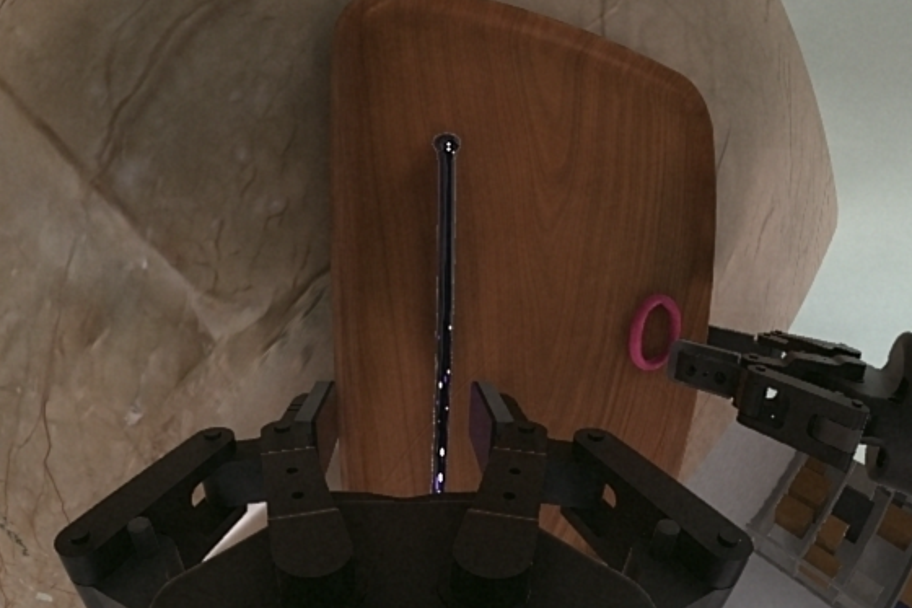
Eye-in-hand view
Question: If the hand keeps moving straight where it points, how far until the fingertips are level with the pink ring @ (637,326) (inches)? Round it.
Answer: 2 inches

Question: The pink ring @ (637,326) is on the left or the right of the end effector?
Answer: Right

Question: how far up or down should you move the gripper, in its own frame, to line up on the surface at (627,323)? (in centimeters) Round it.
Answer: 2 centimeters up

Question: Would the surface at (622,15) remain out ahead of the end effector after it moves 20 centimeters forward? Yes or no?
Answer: No

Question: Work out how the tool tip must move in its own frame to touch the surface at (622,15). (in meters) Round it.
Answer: 0.13 meters right, 0.20 meters up, 0.09 meters forward

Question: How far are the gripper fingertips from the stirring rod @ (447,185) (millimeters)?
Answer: 81 millimeters

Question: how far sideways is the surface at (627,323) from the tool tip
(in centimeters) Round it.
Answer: 11 centimeters right

